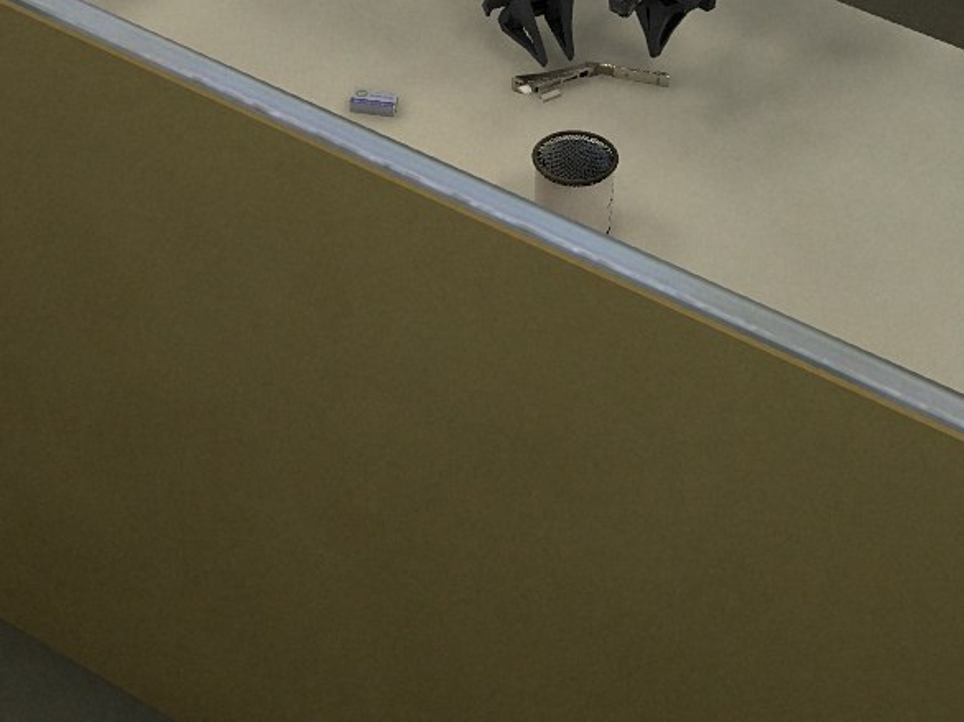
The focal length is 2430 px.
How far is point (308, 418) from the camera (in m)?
2.503
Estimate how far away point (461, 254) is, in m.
2.230
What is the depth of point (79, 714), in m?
3.003
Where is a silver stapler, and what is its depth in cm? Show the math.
Position in the image: (658, 79)
Endpoints: (511, 79), (661, 72)
Apparent span = √((661 - 511)² + (79 - 72)²) = 150 px
True span ≈ 17.4 cm
Distance = focal length × true span / apparent span = 2430 × 17.4 / 150 = 281.9 cm
